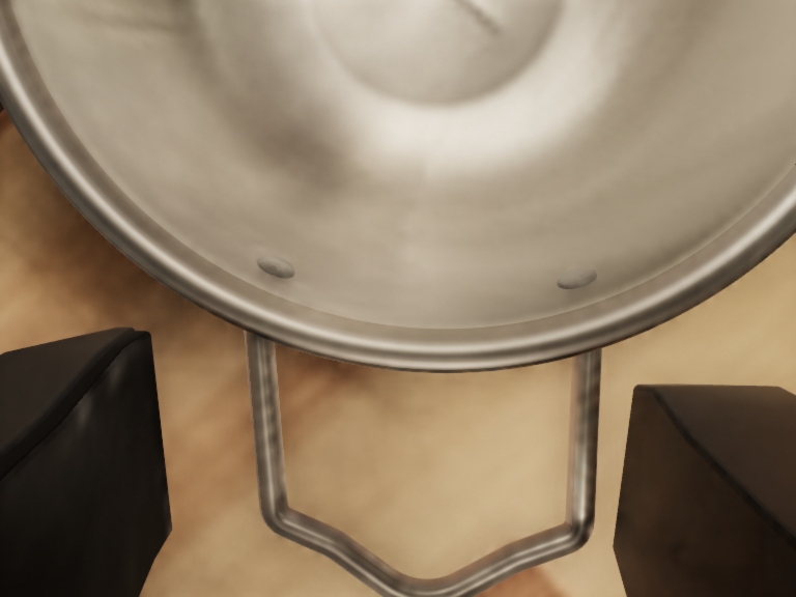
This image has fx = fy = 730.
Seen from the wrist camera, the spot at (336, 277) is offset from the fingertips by 0.3 in to the left.
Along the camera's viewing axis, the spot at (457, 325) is 3.0 in out.
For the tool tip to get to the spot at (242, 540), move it 0.9 in to the left, 1.1 in down and 1.0 in forward.
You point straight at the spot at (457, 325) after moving 0.2 in to the right and 0.5 in up.
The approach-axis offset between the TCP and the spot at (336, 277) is 0.7 in.
